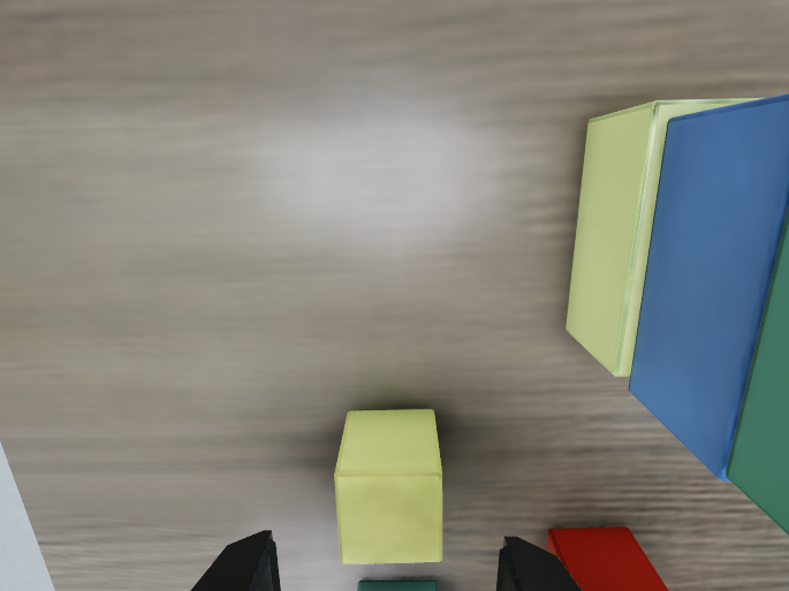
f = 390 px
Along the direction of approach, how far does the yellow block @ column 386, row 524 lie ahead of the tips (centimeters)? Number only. 1.1
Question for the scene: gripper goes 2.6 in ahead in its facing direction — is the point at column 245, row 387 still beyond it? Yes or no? no
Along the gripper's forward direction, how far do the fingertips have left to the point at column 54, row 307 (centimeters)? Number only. 3.9
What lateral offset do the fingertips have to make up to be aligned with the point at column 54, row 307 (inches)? 4.0 to the left
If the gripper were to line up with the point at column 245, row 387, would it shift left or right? left
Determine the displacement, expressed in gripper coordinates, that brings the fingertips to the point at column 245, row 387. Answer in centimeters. 4.7 to the left, then 2.4 up, then 4.0 forward
